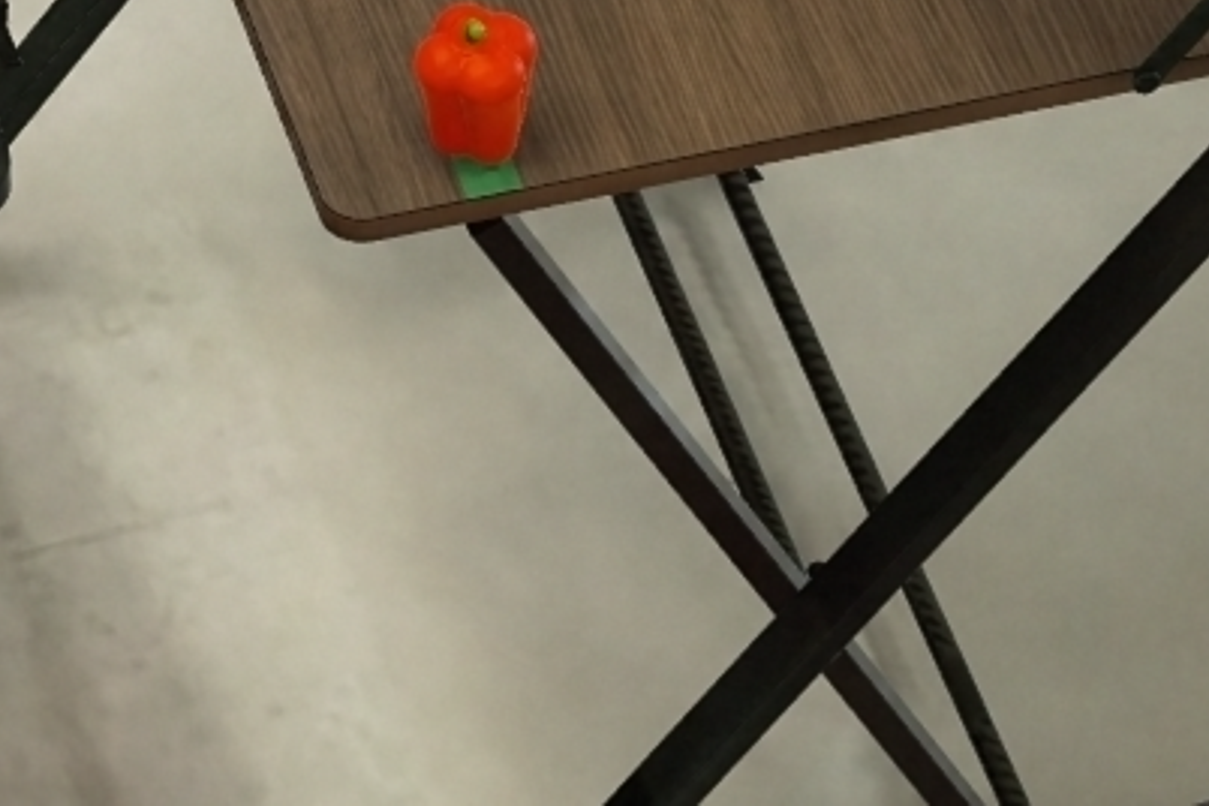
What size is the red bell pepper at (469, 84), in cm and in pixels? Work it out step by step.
Actual size ≈ 6.4 cm
Opposite edges: (454, 156), (486, 9)
Apparent size = √((486 − 454)² + (156 − 9)²) = 150 px
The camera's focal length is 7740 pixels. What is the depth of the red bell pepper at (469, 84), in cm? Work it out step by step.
Depth = focal length × actual size / apparent size = 7740 × 6.4 / 150 = 330.2 cm
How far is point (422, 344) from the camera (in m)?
4.03
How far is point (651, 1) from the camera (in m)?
3.24
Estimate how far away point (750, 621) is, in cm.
389.9
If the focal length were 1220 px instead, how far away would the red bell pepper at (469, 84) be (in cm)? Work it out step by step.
Depth = focal length × actual size / apparent size = 1220 × 6.4 / 150 = 52.1 cm
